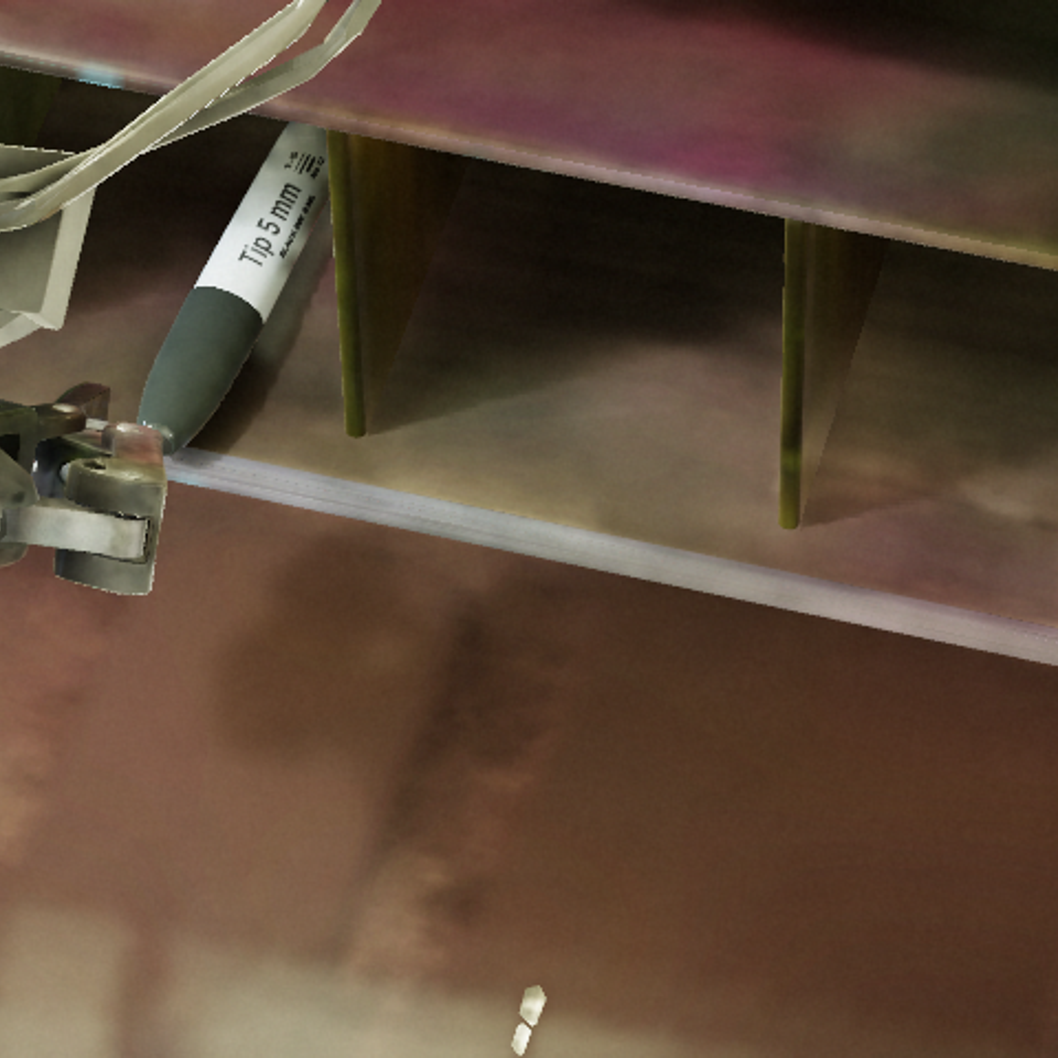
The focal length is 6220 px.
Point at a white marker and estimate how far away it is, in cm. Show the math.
Position in the image: (289, 173)
Endpoints: (243, 198), (310, 233)
Size in pixels = √((310 − 243)² + (233 − 198)²) = 76 px
Physical size ≈ 2.1 cm
Distance from the camera = focal length × physical size ÷ size in pixels = 6220 × 2.1 ÷ 76 = 171.9 cm
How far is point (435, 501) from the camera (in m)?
1.66
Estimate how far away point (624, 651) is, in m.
1.64
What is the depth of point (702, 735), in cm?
161.9
